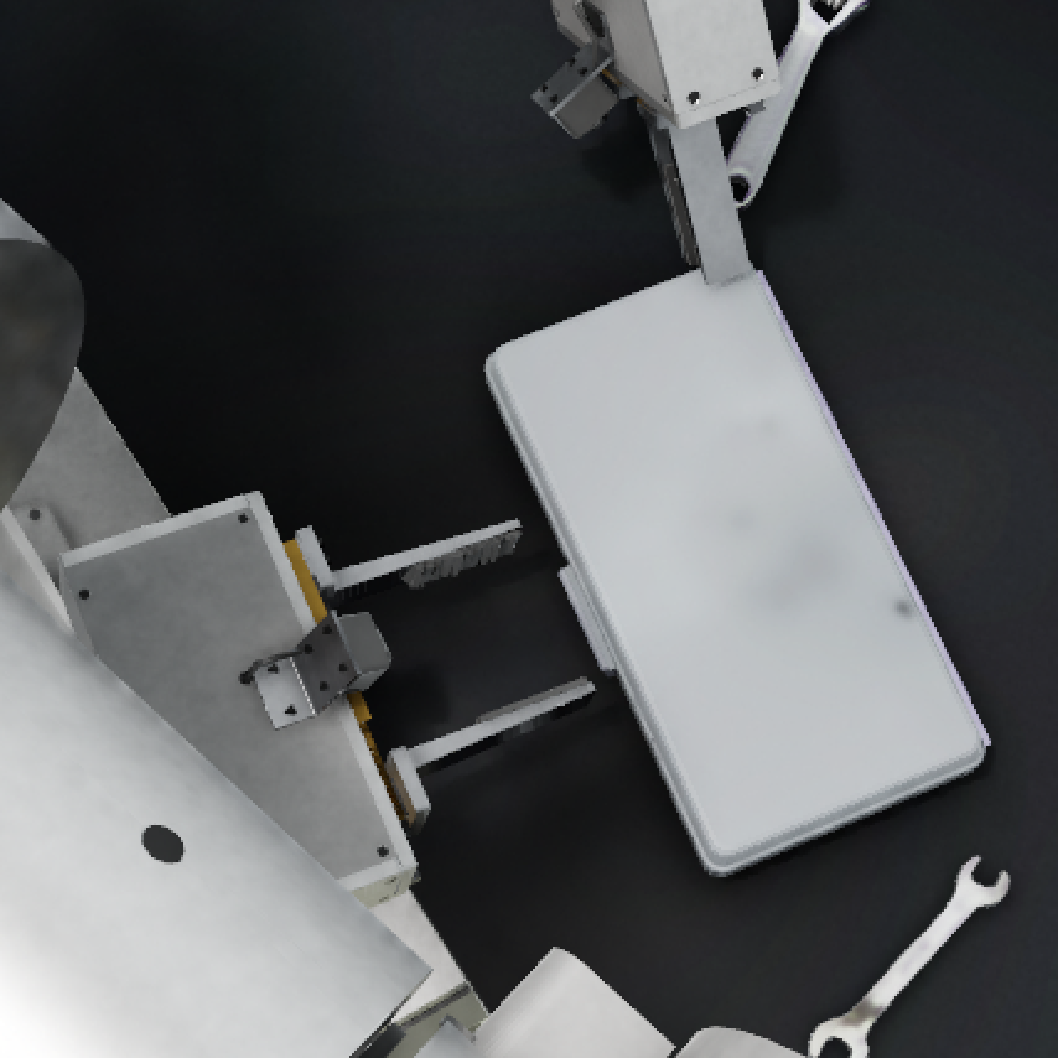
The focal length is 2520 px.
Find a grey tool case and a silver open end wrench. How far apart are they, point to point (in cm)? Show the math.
Grey tool case: pixel (709, 442), depth ≈ 105.2 cm
Silver open end wrench: pixel (918, 952), depth ≈ 102.3 cm
Gap in the image plane ≈ 22.5 cm
Depth gap = 105.2 - 102.3 = 2.9 cm
Total distance = √(gap in the image plane² + depth gap²) = √(22.5² + 2.9²) = 22.7 cm
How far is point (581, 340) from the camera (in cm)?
106.4
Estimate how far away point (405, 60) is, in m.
1.144
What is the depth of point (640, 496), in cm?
104.4
